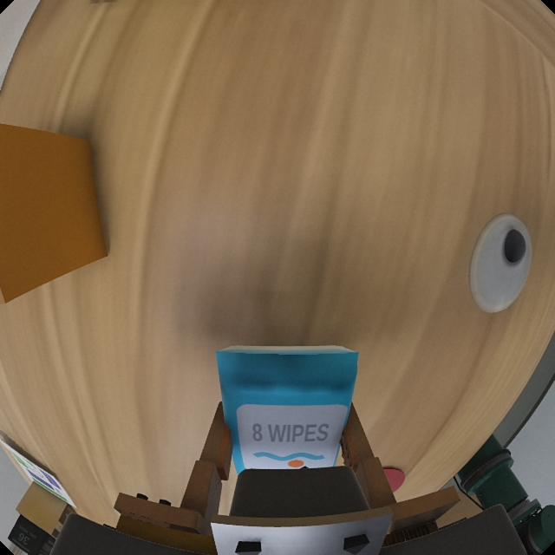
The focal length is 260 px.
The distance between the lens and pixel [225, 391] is 9 cm.
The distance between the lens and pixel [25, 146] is 7 cm.
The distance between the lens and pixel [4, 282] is 6 cm.
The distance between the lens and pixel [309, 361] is 9 cm.
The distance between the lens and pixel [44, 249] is 8 cm.
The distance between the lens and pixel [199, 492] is 6 cm.
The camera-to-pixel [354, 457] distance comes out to 8 cm.
